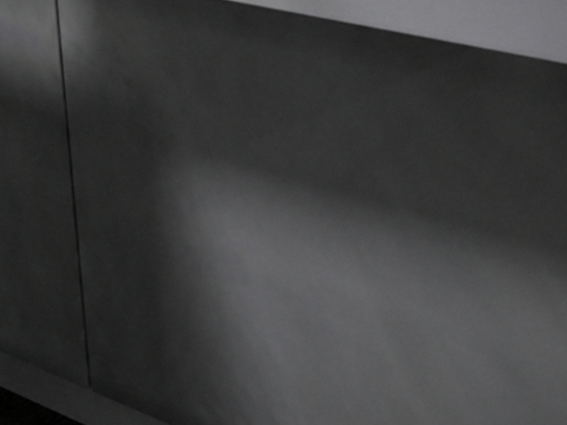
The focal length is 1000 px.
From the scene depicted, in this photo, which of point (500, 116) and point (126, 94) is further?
point (126, 94)

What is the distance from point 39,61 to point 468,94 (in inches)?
17.01

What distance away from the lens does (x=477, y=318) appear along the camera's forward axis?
0.807m

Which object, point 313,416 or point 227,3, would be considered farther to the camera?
point 313,416

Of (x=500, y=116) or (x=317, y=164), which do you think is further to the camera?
(x=317, y=164)

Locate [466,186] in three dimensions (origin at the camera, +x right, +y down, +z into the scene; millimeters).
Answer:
(140, -20, 763)

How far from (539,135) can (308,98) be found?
19.1cm

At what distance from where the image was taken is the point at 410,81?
2.463 ft

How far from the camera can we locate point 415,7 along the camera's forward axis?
52.6 cm

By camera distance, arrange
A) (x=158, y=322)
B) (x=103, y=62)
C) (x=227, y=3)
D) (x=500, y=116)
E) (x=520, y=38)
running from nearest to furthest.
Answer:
(x=520, y=38), (x=500, y=116), (x=227, y=3), (x=103, y=62), (x=158, y=322)

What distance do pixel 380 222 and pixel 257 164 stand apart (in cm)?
12.1

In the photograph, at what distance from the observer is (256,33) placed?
806 mm

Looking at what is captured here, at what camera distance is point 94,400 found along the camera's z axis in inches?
47.72

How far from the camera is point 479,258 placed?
2.569 feet

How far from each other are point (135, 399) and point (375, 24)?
0.652 meters

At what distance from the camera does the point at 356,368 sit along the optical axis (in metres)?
0.897

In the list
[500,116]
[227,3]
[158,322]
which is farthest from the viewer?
[158,322]

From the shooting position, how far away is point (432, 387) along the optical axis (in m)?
0.861

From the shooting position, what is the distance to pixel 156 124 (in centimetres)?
90.3

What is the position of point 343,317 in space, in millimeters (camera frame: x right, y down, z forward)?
(53, 92, 880)

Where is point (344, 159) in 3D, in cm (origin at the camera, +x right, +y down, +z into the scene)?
(4.9, -4.3, 81.2)

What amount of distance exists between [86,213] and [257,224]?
0.208m

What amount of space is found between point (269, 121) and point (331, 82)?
0.074 m
